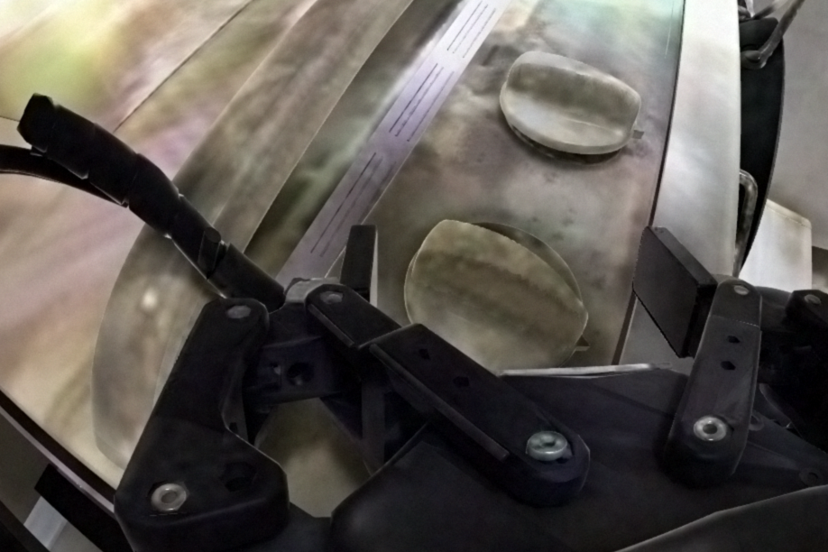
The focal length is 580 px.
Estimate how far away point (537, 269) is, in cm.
14.9
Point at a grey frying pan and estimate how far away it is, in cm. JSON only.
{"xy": [759, 119], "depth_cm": 28.4}
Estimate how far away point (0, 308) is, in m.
0.203
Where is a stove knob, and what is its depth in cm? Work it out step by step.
Position in the image: (552, 105)
Edges: (553, 158), (590, 65)
Apparent span = sqrt((590 - 553)^2 + (158 - 65)^2) = 100 px
True span ≈ 3.7 cm
Depth = focal length * true span / apparent span = 580 * 3.7 / 100 = 21.5 cm
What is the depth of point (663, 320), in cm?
14.1
